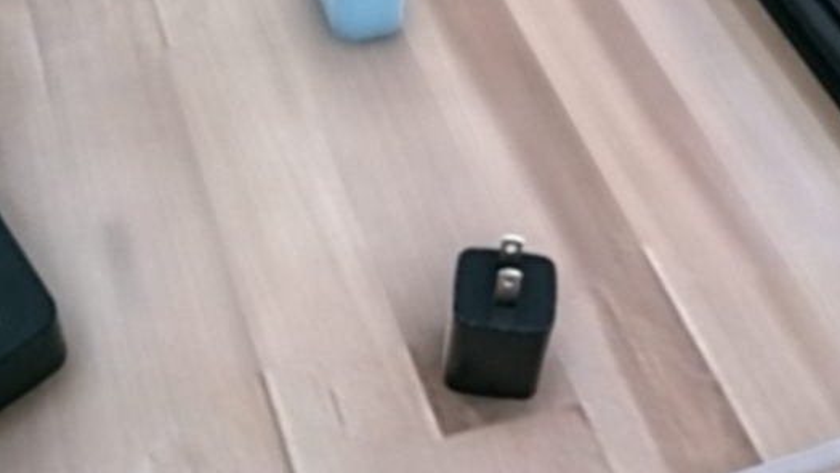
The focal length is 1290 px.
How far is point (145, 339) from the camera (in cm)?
40.9
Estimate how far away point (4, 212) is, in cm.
43.8
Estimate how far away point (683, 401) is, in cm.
40.9
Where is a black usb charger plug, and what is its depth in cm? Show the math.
Location: (516, 337)
Edges: (449, 309), (554, 324)
Apparent size = √((554 − 449)² + (324 − 309)²) = 106 px
Physical size ≈ 3.1 cm
Depth = focal length × physical size ÷ apparent size = 1290 × 3.1 ÷ 106 = 37.7 cm
